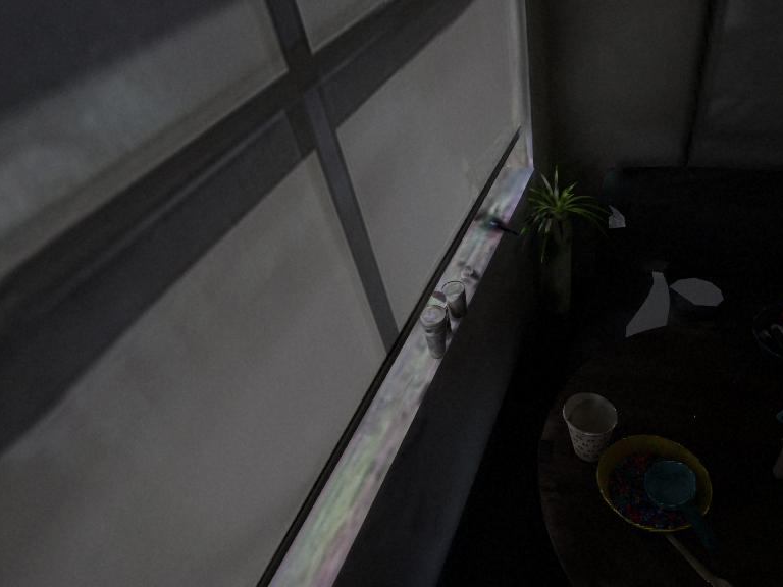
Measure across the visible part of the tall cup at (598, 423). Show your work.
Physical span ≈ 8.8 cm
Edges: (570, 433), (617, 417)
Span in the image = √((617 − 570)² + (433 − 417)²) = 50 px
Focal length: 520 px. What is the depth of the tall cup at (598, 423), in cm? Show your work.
Depth = focal length × physical span / span in the image = 520 × 8.8 / 50 = 91.5 cm
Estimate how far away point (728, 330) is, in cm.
115.5
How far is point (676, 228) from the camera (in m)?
2.15
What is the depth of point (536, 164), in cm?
224.1
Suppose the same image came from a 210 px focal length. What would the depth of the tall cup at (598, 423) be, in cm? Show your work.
Depth = focal length × physical span / span in the image = 210 × 8.8 / 50 = 37.0 cm
